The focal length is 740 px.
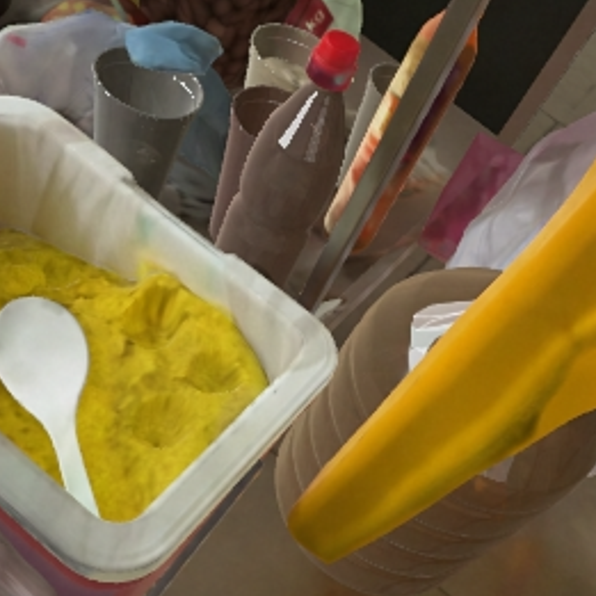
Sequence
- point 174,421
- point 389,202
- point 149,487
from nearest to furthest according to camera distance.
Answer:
point 149,487, point 174,421, point 389,202

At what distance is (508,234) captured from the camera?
0.68 meters

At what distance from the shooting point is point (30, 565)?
1.461 ft

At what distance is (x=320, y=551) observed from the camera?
17.98 inches

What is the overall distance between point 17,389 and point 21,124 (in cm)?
20.5

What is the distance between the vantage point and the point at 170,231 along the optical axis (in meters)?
0.56

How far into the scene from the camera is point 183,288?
0.57 meters

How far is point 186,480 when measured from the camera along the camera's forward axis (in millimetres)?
426

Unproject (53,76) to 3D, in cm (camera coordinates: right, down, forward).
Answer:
(-21.5, -19.2, 68.8)

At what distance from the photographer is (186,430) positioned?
529 mm

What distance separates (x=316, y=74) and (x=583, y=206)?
298 millimetres

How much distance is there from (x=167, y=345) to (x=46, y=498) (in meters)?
0.20

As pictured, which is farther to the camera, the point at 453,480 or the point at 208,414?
the point at 208,414

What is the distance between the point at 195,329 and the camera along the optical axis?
0.56 meters

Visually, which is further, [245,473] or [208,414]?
[208,414]

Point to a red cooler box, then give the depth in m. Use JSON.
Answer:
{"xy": [5, 158], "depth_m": 0.602}

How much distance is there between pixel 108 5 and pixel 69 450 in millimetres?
525

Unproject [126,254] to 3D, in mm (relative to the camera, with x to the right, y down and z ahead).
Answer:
(-135, -32, 594)

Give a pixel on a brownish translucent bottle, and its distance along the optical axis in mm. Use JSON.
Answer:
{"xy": [275, 206], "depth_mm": 612}
